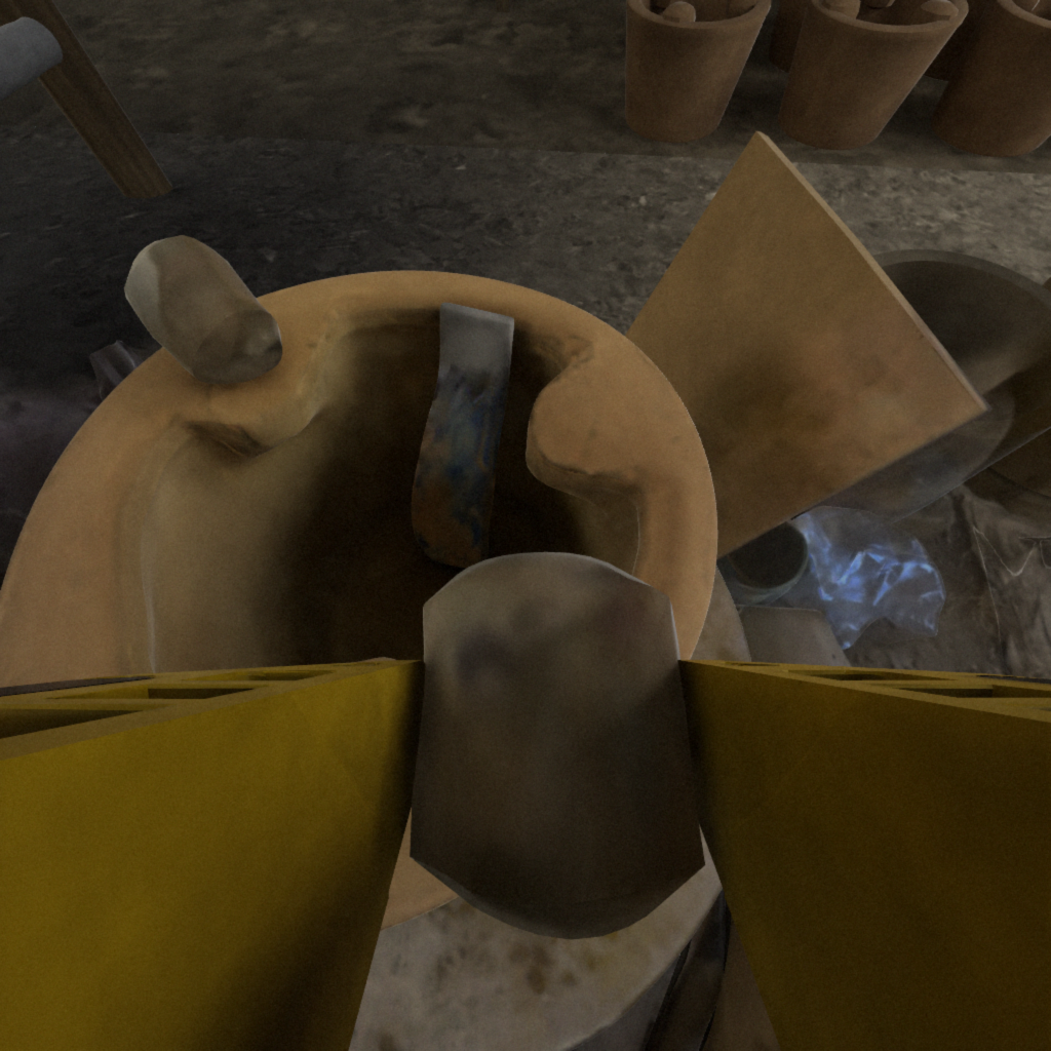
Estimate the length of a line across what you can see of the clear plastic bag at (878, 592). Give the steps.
True size ≈ 19.5 cm
Endpoints: (793, 520), (930, 636)
Size in pixels = √((930 - 793)² + (636 - 520)²) = 180 px
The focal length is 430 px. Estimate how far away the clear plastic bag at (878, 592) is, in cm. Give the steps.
Depth = focal length · true size / size in pixels = 430 · 19.5 / 180 = 46.6 cm
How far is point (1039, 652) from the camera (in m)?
0.513
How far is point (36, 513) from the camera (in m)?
0.170
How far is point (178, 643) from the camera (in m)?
0.202
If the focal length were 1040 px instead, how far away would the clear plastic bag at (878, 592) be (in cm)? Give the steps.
Depth = focal length · true size / size in pixels = 1040 · 19.5 / 180 = 112.7 cm
